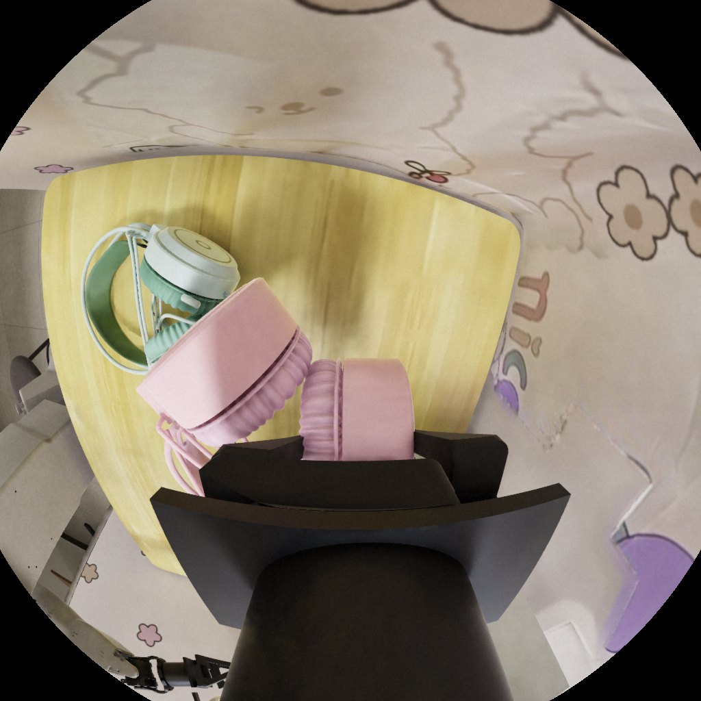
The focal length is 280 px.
- What's the z-distance of the green headphones at (185, 282) from the camera?
- It's about 18.9 cm away.
- what is distance of the surface at (399, 285) to the camera
- It's about 30.8 cm away.
- Could you figure out which of the surface at (313, 242) and the pink headphones at (259, 343) is farther away?
- The surface at (313, 242) is further away.
